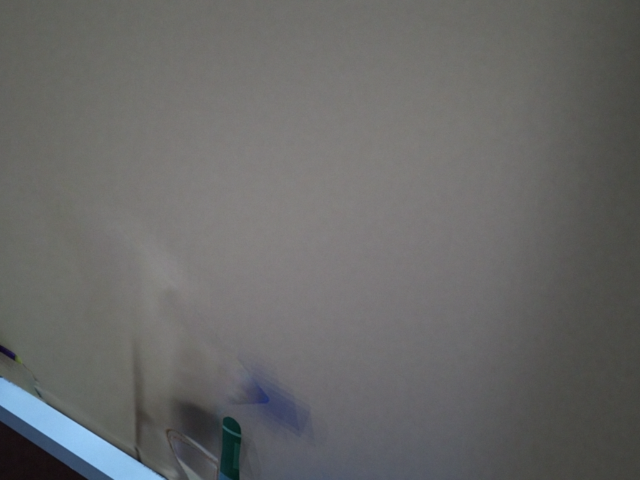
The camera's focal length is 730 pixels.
- Is pixel (236, 463) more distant from the camera than 100cm? Answer yes or no.
- No.
- how far away is the dark green cylinder near (227, 471) from the camera in this shot
Give it in centimeters. Tell me briefly.
- 83.2cm.
- Pick the nearer of pixel (11, 356) and pixel (220, 465). Answer in a sentence.
- Pretty sure it's pixel (220, 465).
- What is the distance between the dark green cylinder near (227, 471) and pixel (236, 463), measured point to point, in centimeters? Answer in a sentence.
- I get 2.2cm.
- Looking at this photo, what's the depth of pixel (222, 476), in centimeters? Tell me briefly.
- About 84.2cm from the camera.
- Pixel (224, 448) closer than 130cm to the lens? Answer yes or no.
- Yes.
- What's the camera depth reading for pixel (236, 431), in centimeters? Answer in a sentence.
- I'd say 80.0cm.
